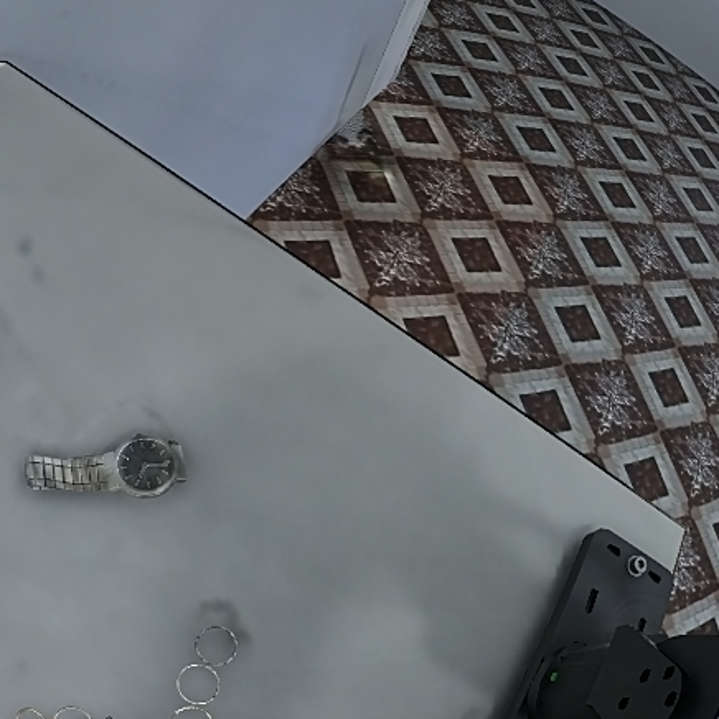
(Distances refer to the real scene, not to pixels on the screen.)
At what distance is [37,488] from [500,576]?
246 mm

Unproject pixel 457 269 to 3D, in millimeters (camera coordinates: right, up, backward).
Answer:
(221, 199, -1456)

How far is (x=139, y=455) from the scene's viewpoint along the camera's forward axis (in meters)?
0.299

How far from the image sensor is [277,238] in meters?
1.340

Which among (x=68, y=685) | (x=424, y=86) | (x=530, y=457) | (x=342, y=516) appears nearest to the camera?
(x=68, y=685)

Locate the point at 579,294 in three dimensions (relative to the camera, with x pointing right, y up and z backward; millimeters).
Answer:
(540, 149, -1548)

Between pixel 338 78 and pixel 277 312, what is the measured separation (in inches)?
41.17

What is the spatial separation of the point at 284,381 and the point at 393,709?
0.185 m

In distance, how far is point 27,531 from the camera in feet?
0.921

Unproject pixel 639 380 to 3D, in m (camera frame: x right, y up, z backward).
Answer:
(0.668, -0.062, -1.485)

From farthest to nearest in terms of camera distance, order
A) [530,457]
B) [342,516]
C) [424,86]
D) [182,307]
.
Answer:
1. [424,86]
2. [530,457]
3. [182,307]
4. [342,516]

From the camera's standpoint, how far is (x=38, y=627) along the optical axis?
0.864 ft

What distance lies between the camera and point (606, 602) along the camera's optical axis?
0.342 metres

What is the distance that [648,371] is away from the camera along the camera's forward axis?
4.947 feet

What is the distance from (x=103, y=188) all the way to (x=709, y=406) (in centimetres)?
157.8

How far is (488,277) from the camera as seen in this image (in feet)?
4.840

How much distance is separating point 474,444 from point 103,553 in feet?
0.700

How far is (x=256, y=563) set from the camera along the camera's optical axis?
31.2cm

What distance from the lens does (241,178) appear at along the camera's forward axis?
1.147 meters

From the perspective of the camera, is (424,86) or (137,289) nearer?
(137,289)

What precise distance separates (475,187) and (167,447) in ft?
4.715

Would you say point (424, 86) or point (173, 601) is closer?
point (173, 601)

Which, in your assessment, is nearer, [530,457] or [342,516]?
[342,516]
